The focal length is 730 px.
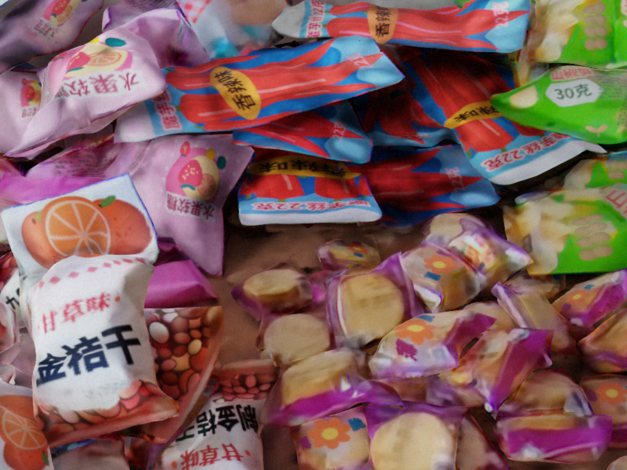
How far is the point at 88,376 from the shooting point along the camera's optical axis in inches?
13.18

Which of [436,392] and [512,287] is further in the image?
[512,287]

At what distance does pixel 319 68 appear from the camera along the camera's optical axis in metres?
0.56

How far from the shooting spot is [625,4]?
1.842 ft

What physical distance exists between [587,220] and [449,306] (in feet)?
0.41

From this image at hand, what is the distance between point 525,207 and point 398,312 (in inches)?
6.60

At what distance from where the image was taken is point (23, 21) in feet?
1.85

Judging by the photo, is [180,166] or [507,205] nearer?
[180,166]

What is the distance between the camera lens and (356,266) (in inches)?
19.44

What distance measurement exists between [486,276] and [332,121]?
0.17 meters

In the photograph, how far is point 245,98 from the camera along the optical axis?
1.705 ft

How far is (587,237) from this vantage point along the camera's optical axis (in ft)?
1.54

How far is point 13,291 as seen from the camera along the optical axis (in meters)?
0.45

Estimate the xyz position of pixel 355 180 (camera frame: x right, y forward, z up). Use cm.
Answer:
(3.2, 54.3, 4.0)

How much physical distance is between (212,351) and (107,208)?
0.09m

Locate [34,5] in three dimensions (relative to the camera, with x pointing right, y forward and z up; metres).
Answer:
(-0.214, 0.560, 0.175)

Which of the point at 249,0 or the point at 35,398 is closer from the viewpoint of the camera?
the point at 35,398

